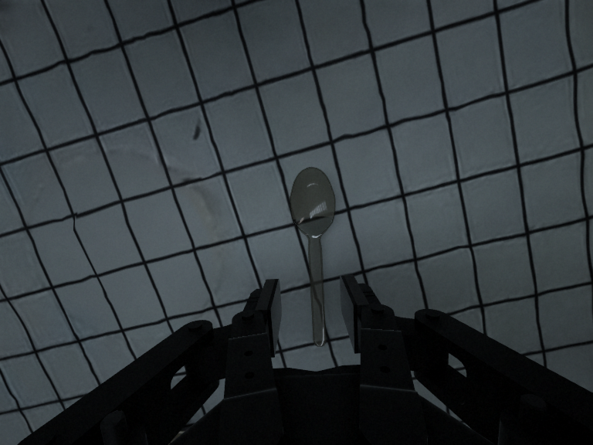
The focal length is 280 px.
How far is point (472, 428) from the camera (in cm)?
8.4
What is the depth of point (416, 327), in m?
0.10
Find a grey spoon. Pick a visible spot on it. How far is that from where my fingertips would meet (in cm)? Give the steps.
Where the fingertips would meet: at (310, 299), depth ≈ 14.9 cm
Grey spoon: at (313, 205), depth ≈ 19.5 cm
Forward = object depth - fingertip depth = 19.5 - 14.9 = 4.6 cm
Right of the fingertips ≈ 0.5 cm
Down from the fingertips ≈ -5.1 cm
Total distance = √(forward² + right² + down²) = √(4.6² + 0.5² + (-5.1)²) = 6.9 cm
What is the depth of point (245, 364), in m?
0.08
